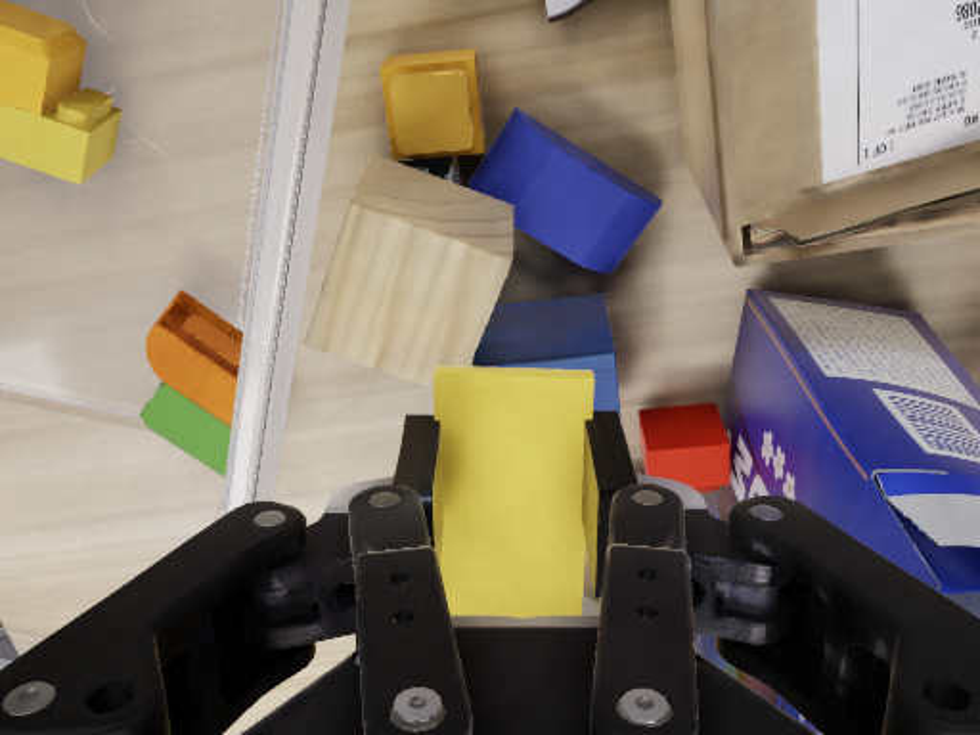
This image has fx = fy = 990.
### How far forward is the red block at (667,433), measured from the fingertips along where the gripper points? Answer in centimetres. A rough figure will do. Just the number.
17

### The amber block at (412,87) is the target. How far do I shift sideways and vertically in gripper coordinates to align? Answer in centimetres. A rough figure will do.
3 left, then 6 up

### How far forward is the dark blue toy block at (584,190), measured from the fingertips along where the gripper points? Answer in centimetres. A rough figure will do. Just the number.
15

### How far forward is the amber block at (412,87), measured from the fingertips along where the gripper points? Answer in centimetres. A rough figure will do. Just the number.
15

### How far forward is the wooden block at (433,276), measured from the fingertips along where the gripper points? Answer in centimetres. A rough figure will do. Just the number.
10

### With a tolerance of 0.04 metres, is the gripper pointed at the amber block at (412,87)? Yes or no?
No

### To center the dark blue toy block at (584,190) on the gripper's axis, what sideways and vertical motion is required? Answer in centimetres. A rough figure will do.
3 right, then 3 up

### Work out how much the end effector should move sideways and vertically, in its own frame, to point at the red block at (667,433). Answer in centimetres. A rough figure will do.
7 right, then 7 down

